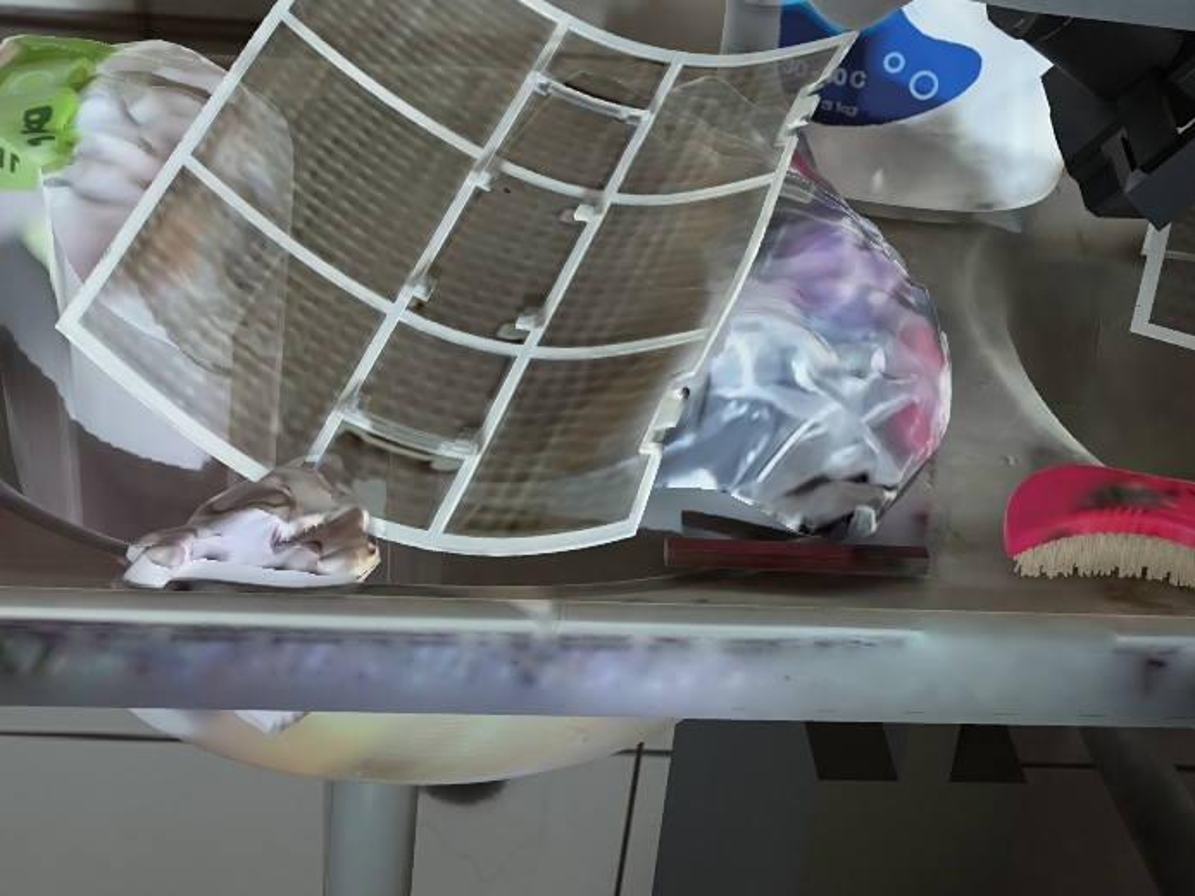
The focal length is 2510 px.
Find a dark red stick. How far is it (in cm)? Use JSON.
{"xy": [687, 552], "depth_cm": 95.7}
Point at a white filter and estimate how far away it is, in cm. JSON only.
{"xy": [278, 323], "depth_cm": 98.2}
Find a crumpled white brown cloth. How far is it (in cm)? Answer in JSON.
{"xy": [259, 533], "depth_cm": 91.7}
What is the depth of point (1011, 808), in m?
1.184
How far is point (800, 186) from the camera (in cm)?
109.5
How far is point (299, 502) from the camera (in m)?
0.937
